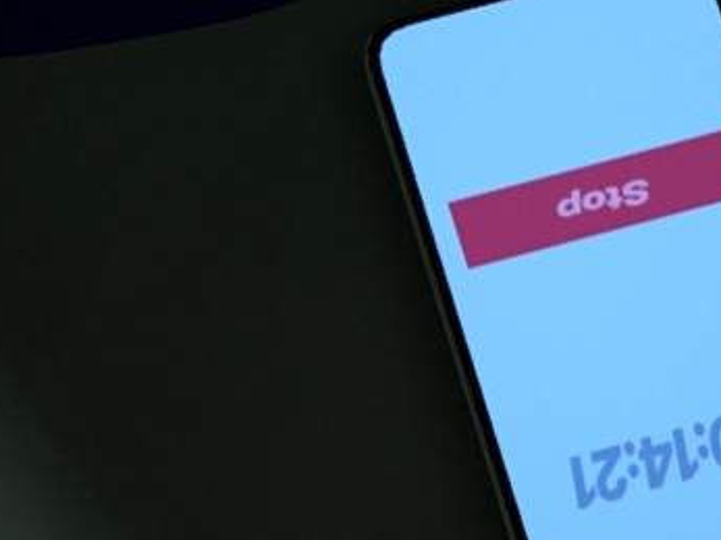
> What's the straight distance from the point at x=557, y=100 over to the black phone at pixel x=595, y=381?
60 mm.
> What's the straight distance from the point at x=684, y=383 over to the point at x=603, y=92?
63 mm.
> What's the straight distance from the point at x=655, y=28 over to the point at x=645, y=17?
3 mm.
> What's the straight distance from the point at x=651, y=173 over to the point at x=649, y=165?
2 mm.
